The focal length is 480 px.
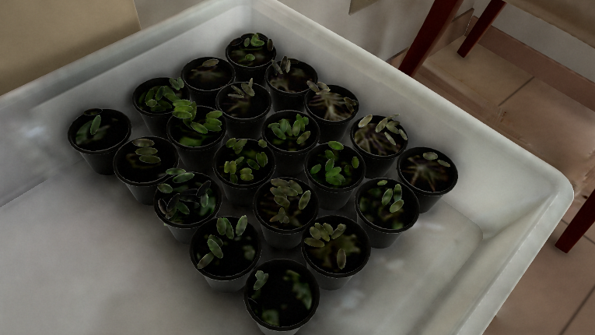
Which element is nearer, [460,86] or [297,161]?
[297,161]

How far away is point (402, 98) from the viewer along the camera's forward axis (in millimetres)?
474

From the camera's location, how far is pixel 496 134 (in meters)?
0.432

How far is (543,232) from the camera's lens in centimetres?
36.8

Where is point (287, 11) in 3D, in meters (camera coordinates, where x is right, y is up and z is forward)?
(-0.011, 0.171, 0.527)

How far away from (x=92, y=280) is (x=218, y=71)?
0.808ft

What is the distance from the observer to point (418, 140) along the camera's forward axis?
0.481 meters

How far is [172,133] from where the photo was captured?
1.507 feet

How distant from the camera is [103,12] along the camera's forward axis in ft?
1.654

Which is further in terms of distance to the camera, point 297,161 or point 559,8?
point 559,8

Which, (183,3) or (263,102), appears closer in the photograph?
(263,102)

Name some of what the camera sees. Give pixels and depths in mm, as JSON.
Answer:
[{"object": "small potted plant", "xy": [237, 179], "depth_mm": 425}]

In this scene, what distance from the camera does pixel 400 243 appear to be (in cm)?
44.6

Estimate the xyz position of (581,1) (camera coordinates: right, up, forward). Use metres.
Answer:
(0.453, 0.264, 0.768)

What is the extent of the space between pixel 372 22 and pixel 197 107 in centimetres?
71.7

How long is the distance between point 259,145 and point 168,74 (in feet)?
0.506

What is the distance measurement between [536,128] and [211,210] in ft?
3.647

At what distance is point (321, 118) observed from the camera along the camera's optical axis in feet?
1.595
